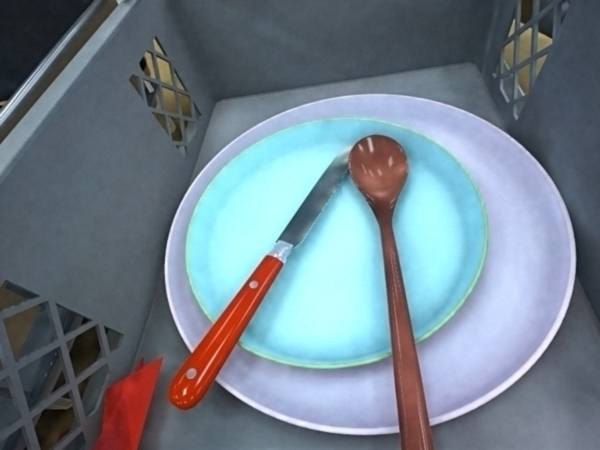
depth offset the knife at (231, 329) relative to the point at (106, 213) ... -1.1 in.
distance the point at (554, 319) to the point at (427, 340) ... 2.3 in.
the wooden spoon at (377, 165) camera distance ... 9.6 in.
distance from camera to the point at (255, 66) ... 12.6 in.
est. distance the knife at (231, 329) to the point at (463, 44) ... 12.1 in.
